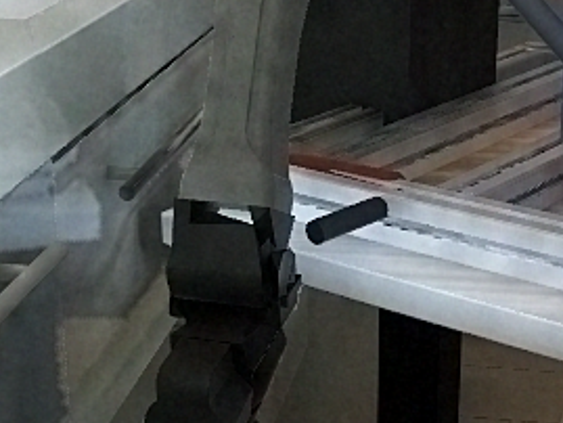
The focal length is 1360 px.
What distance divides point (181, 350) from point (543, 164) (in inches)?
13.71

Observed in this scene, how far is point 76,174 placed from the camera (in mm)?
948

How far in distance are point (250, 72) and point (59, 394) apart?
0.855ft

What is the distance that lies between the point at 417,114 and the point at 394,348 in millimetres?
260

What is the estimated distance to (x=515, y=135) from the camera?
1259 mm

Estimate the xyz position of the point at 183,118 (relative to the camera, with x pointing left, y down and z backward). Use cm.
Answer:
(8.8, -8.3, -122.0)

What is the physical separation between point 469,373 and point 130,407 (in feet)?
3.390

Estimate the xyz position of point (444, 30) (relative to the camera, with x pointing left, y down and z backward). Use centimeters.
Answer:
(-14.4, -16.0, -120.0)

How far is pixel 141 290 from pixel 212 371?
0.301 m

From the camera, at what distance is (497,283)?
92.3 centimetres

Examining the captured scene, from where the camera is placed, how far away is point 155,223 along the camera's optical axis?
1.155m

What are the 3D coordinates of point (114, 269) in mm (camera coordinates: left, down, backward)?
(129, 44, -1048)

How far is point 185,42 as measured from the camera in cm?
120.9

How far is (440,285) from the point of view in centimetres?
92.1

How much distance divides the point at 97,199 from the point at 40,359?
14.8 cm

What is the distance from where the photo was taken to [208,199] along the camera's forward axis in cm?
87.3

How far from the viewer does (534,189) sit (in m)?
1.066

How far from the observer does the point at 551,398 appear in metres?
2.308
